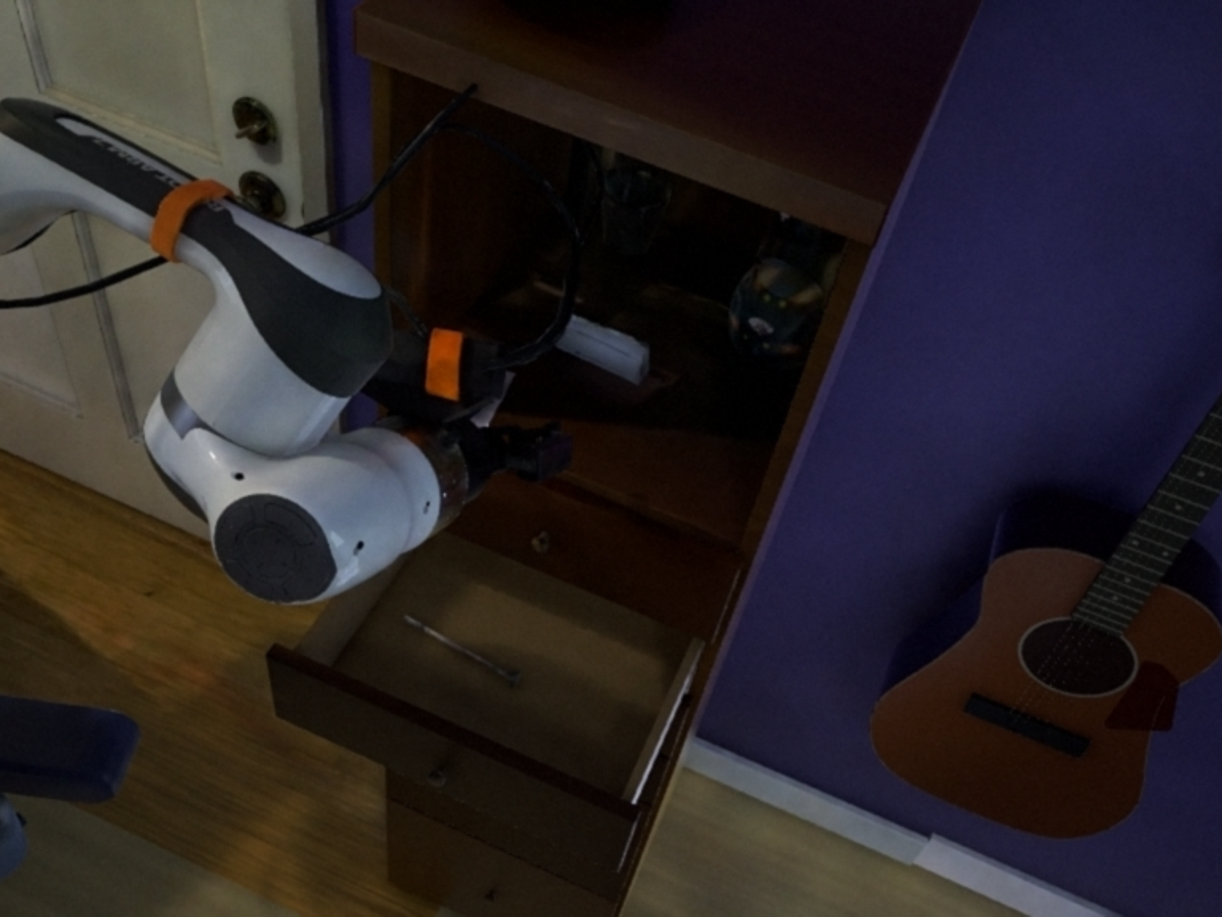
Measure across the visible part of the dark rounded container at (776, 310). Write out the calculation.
Actual span ≈ 10.1 cm
Edges: (757, 364), (792, 266)
Span in pixels = √((792 - 757)² + (364 - 266)²) = 104 px
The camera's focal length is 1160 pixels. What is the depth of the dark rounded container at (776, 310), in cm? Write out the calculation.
Distance from the camera = focal length · actual span / span in pixels = 1160 · 10.1 / 104 = 112.7 cm
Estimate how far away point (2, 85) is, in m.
1.565
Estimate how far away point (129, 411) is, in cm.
201.1
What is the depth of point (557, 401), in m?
1.082
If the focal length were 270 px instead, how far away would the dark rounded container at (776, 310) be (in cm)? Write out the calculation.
Distance from the camera = focal length · actual span / span in pixels = 270 · 10.1 / 104 = 26.2 cm
